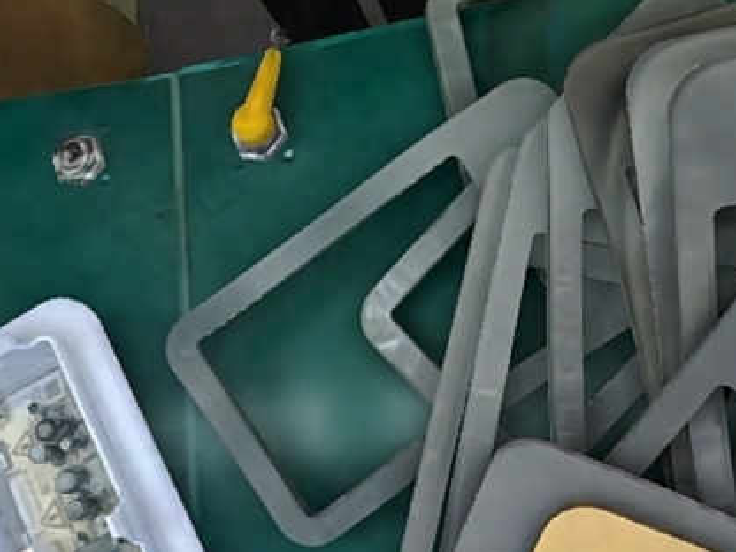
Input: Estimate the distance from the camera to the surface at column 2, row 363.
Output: 27.0cm
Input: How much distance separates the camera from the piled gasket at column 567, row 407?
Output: 23.7cm
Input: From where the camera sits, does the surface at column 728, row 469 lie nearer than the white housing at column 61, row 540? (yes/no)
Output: yes
